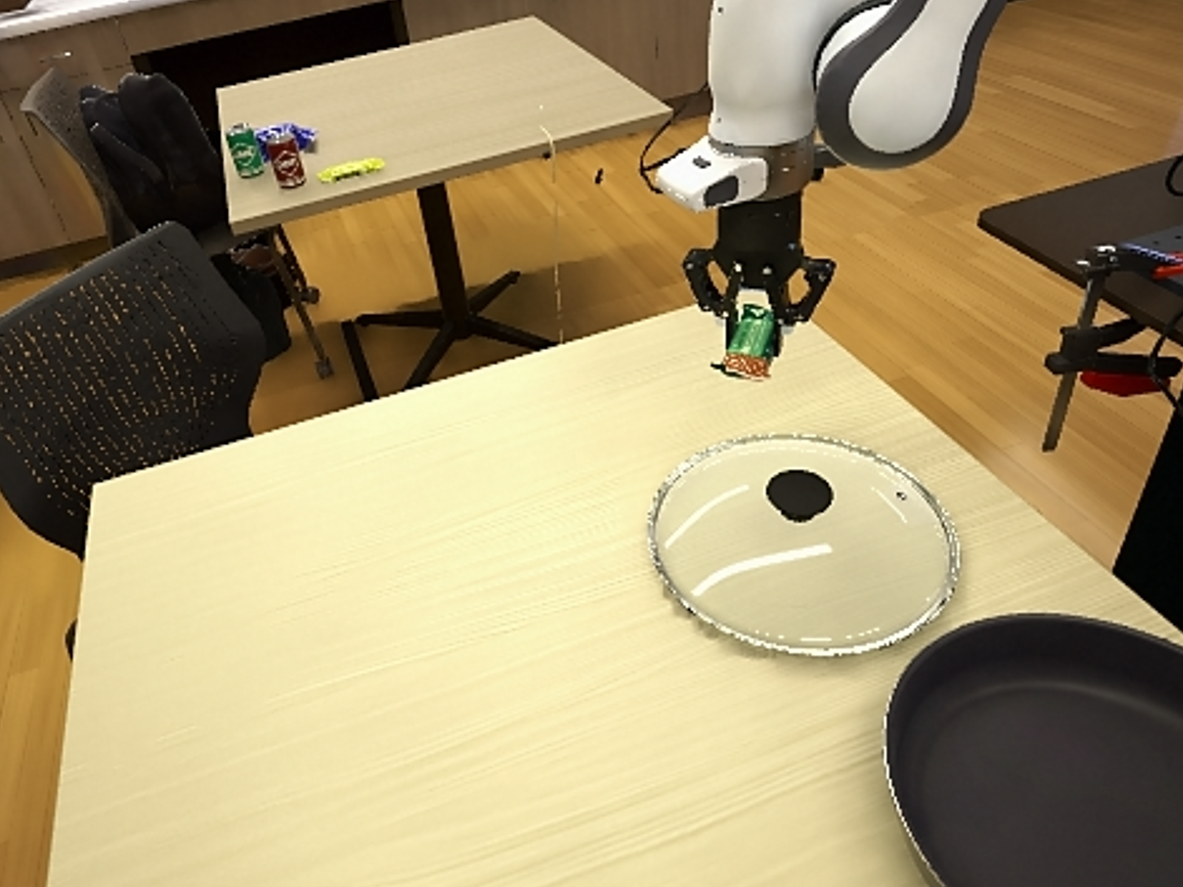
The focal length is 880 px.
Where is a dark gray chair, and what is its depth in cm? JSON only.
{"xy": [74, 523], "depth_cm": 122.5}
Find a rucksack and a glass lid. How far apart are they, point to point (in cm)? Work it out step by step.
Rucksack: pixel (169, 149), depth ≈ 201.3 cm
Glass lid: pixel (739, 521), depth ≈ 81.3 cm
Offset in the image plane ≈ 119.0 cm
Depth offset = 201.3 - 81.3 = 120.0 cm
Total distance = √(offset in the image plane² + depth offset²) = √(119.0² + 120.0²) = 169.0 cm
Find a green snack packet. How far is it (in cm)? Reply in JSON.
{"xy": [752, 330], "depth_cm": 86.6}
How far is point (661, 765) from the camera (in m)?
0.676
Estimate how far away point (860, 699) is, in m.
0.696
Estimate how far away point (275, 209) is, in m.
1.671
